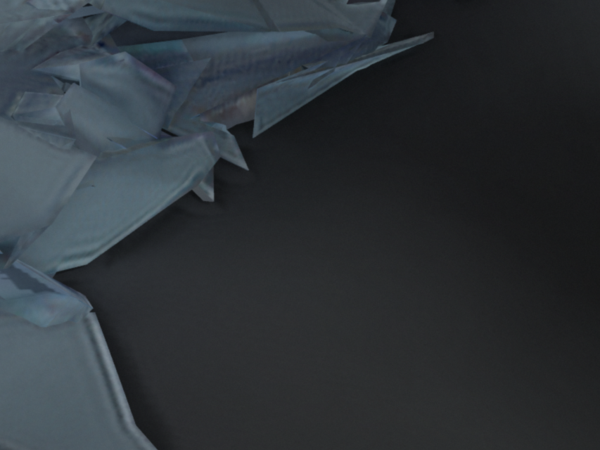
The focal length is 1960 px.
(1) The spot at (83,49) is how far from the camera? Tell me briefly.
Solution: It's roughly 373 mm from the lens.
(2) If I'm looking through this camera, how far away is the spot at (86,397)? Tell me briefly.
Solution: Depth: 361 mm.
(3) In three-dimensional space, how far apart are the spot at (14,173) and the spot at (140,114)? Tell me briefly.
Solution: It comes to 39 mm.
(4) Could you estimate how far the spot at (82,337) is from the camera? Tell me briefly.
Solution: Depth: 371 mm.
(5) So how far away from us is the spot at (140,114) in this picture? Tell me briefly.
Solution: Around 385 mm.
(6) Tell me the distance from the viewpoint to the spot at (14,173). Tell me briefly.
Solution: Roughly 354 mm.
